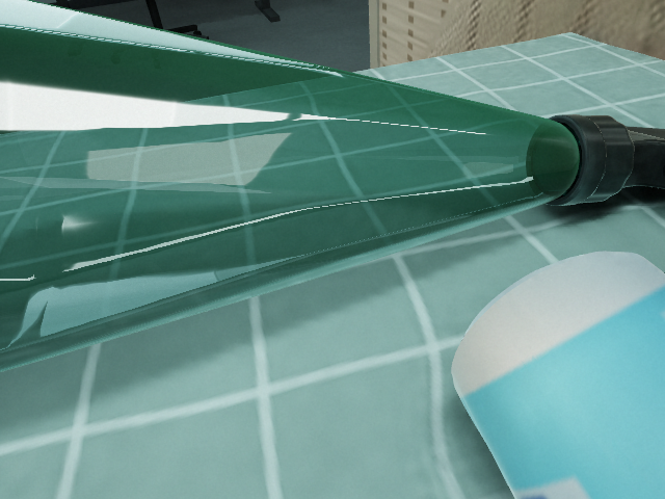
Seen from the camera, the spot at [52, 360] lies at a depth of 132 millimetres.
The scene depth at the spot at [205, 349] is 130 millimetres.
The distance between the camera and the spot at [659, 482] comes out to 55 millimetres.
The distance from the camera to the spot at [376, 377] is 118 millimetres.
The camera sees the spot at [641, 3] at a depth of 288 millimetres.
